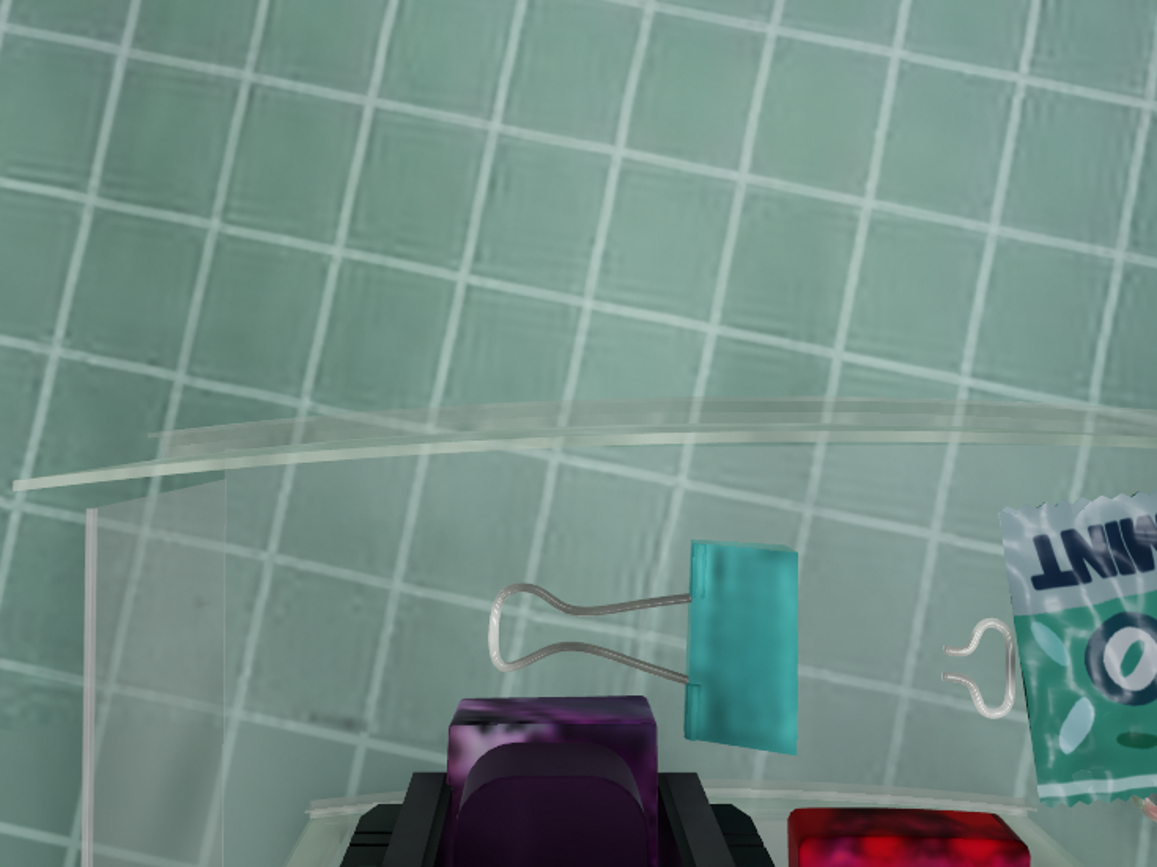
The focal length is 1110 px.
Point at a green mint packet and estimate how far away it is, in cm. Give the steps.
Position in the image: (1091, 638)
Endpoints: (1092, 500), (1134, 794)
Size in the image = √((1134 - 1092)² + (794 - 500)²) = 297 px
Actual size ≈ 5.2 cm
Depth = focal length × actual size / size in the image = 1110 × 5.2 / 297 = 19.4 cm
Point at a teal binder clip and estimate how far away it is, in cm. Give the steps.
Position in the image: (757, 669)
Endpoints: (489, 632), (797, 650)
Size in the image = √((797 - 489)² + (650 - 632)²) = 309 px
Actual size ≈ 5.3 cm
Depth = focal length × actual size / size in the image = 1110 × 5.3 / 309 = 19.0 cm
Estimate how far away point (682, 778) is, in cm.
17.1
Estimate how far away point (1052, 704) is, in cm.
19.3
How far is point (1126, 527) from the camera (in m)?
0.197
